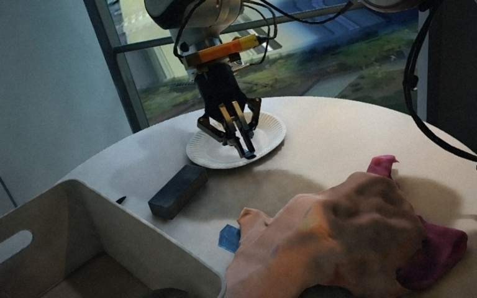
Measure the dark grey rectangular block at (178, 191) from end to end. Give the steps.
True span ≈ 13.3 cm
Edges: (155, 216), (203, 167)
Span in the image = √((203 − 155)² + (216 − 167)²) = 69 px
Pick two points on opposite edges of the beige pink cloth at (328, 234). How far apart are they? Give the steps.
True span ≈ 27.7 cm
Edges: (240, 234), (427, 234)
Span in the image = 427 − 240 = 187 px
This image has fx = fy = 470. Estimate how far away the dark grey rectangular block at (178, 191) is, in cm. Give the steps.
Distance from the camera = focal length × true span ÷ span in the image = 470 × 13.3 ÷ 69 = 90.6 cm
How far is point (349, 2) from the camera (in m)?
0.70
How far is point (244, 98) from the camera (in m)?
0.89
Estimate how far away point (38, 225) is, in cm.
72.3
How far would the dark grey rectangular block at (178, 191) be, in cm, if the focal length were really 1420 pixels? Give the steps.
Distance from the camera = focal length × true span ÷ span in the image = 1420 × 13.3 ÷ 69 = 273.7 cm
